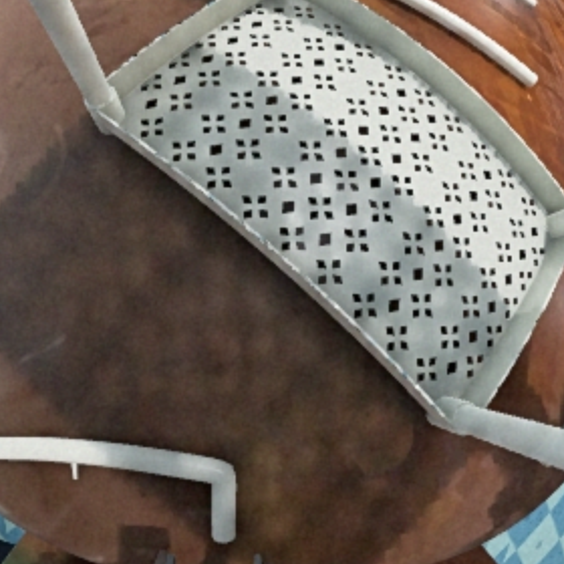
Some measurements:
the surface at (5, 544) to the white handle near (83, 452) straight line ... 1184 mm
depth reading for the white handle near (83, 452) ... 175 mm
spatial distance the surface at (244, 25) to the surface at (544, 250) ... 276 mm
